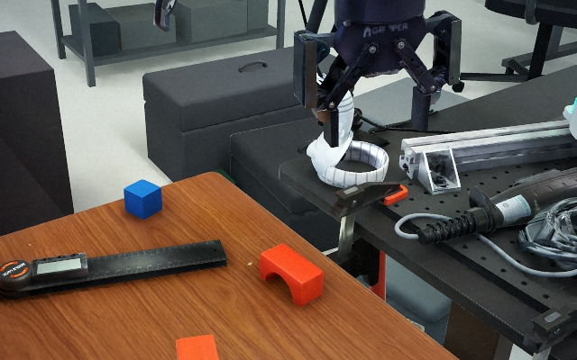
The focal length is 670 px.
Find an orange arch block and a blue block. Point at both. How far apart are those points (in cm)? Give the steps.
Orange arch block: at (276, 259), depth ≈ 64.2 cm
Blue block: at (138, 202), depth ≈ 73.7 cm
Gap in the image plane ≈ 16.1 cm
Depth gap = 73.7 - 64.2 = 9.5 cm
Straight-line distance = √(gap in the image plane² + depth gap²) = √(16.1² + 9.5²) = 18.7 cm
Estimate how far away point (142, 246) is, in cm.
70.2
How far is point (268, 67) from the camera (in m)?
2.35
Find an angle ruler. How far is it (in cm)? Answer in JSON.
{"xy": [34, 279], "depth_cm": 62.1}
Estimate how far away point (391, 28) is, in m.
0.55
